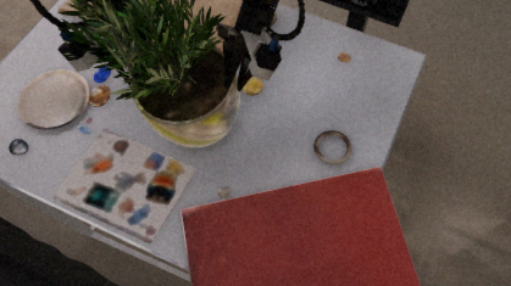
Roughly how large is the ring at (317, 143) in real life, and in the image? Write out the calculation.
True span ≈ 7.4 cm
Opposite edges: (319, 134), (346, 160)
Apparent span = √((346 - 319)² + (160 - 134)²) = 37 px
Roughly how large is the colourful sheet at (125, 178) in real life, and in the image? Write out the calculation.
True span ≈ 16.0 cm
Opposite edges: (105, 223), (142, 144)
Apparent span = √((142 - 105)² + (223 - 144)²) = 87 px
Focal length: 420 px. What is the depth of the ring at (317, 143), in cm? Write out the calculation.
Distance = focal length × true span / apparent span = 420 × 7.4 / 37 = 84.0 cm
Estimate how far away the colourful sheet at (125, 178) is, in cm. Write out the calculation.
Distance = focal length × true span / apparent span = 420 × 16.0 / 87 = 77.2 cm
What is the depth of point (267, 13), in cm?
68.5
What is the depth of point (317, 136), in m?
0.84
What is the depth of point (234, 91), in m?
0.73
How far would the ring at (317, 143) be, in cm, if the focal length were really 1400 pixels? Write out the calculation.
Distance = focal length × true span / apparent span = 1400 × 7.4 / 37 = 280.0 cm
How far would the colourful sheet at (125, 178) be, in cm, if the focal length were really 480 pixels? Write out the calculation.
Distance = focal length × true span / apparent span = 480 × 16.0 / 87 = 88.3 cm
